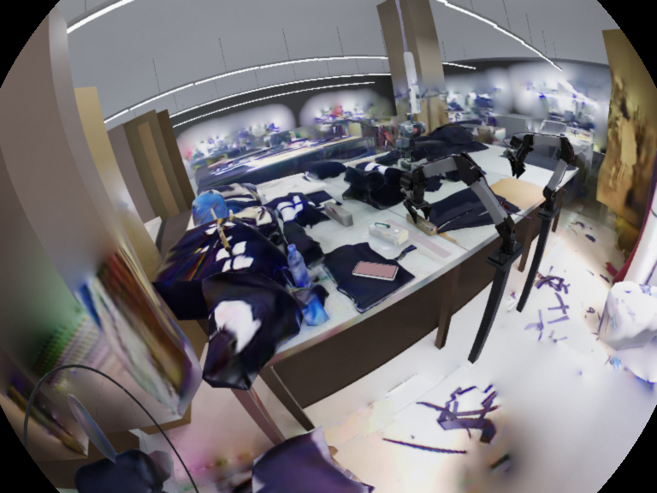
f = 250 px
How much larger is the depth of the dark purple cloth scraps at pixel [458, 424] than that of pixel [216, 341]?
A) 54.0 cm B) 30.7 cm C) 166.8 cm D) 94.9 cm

B) 30.7 cm

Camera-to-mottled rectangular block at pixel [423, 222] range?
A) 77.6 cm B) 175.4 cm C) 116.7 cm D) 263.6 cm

C) 116.7 cm

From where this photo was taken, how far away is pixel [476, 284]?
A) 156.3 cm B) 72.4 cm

A) 156.3 cm

